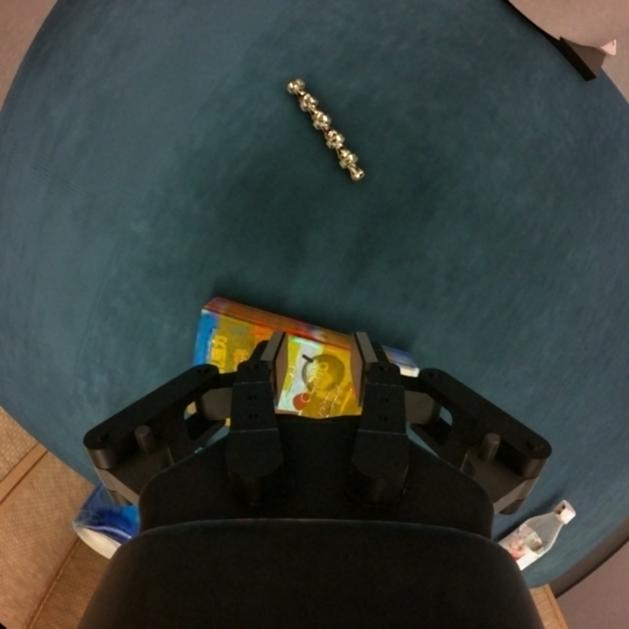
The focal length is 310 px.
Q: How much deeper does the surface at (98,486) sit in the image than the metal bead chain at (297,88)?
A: Roughly 1.6 in.
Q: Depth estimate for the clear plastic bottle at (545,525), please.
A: Roughly 10.5 in from the viewpoint.
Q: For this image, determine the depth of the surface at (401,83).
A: Approximately 6.5 in.
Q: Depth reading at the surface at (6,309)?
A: The surface at (6,309) sits about 8.8 in away.
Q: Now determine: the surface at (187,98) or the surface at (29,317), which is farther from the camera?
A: The surface at (29,317) is further away.
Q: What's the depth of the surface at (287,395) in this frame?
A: It's 8.1 in away.
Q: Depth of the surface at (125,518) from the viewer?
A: The camera is 7.2 in from the surface at (125,518).
